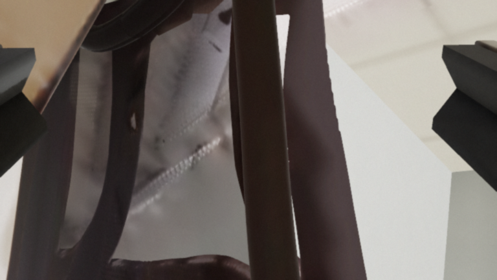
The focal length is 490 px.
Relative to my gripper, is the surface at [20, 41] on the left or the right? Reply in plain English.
I'd say left.

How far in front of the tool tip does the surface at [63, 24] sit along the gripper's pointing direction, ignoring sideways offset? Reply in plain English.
The surface at [63, 24]: 135 millimetres.

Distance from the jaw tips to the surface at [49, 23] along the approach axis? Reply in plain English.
Approx. 126 millimetres.

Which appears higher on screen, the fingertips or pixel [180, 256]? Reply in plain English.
The fingertips are higher in the picture.

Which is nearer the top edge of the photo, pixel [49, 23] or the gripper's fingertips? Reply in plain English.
Pixel [49, 23] is nearer the top of the photo than the gripper's fingertips.

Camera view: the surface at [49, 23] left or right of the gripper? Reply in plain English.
Should be left.

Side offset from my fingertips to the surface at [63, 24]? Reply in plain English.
93 millimetres to the left or so.

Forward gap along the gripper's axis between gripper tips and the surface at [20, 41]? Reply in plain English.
About 107 millimetres, forward only.

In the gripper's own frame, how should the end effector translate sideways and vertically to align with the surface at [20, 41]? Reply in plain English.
It's 105 millimetres to the left and 11 millimetres down.

